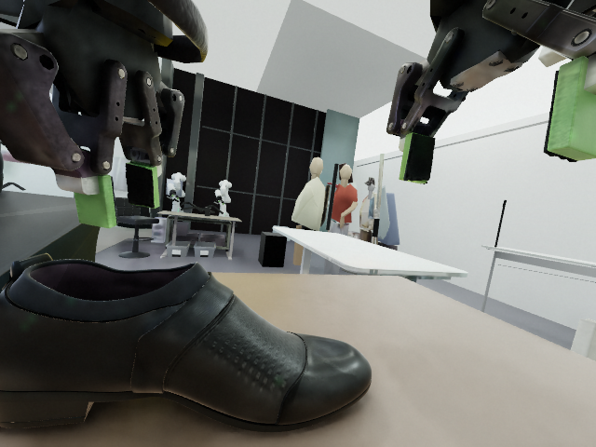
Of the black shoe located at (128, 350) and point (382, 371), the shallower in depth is the black shoe located at (128, 350).
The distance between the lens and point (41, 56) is 10.3 centimeters.
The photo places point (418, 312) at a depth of 39.5 centimeters.
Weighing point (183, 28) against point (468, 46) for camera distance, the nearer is point (183, 28).
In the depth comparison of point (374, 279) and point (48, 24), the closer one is point (48, 24).
